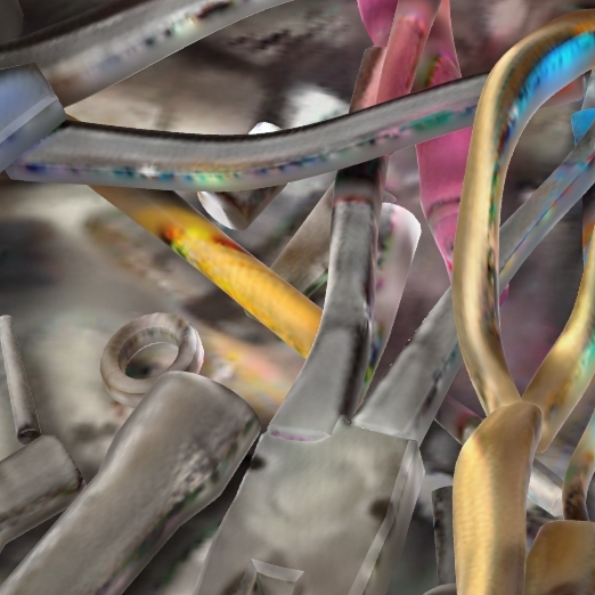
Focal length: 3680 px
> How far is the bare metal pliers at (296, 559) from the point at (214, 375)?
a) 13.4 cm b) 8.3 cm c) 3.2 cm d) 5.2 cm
b
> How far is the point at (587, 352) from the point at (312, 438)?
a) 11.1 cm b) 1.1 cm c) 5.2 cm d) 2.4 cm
c
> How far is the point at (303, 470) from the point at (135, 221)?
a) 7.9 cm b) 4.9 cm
a
